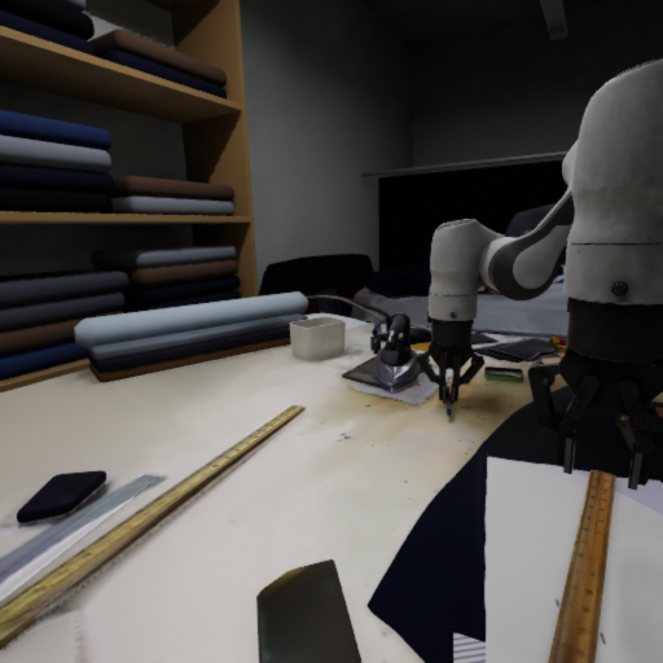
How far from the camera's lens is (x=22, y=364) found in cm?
115.4

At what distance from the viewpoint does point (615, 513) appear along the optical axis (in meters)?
0.54

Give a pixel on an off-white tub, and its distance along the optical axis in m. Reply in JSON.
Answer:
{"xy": [311, 346], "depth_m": 1.209}

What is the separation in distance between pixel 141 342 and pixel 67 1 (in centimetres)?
93.7

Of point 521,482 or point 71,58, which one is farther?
point 71,58

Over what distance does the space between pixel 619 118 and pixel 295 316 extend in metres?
1.15

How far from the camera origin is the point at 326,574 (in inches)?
16.38

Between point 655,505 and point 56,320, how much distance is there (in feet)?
4.53

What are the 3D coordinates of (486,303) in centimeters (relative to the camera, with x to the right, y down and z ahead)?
(70.6, -12.7, 200.7)

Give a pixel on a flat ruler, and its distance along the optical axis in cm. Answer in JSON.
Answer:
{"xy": [106, 510], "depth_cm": 57.4}

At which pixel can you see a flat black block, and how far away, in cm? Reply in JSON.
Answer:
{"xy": [67, 486], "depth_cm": 60.4}

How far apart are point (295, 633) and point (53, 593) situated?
0.843ft

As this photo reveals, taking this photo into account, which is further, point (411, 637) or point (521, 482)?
point (521, 482)

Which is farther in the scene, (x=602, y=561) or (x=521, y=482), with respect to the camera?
(x=521, y=482)

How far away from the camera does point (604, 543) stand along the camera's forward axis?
48.2cm

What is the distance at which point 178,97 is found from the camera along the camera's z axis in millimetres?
1525

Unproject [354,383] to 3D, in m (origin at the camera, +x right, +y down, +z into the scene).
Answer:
(0.053, 0.123, 1.028)

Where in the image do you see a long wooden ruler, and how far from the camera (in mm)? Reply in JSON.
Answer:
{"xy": [48, 587], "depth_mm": 441}

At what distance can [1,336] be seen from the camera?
1.11 m

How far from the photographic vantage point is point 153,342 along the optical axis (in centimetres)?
114.6

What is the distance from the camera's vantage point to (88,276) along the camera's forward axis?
4.246ft
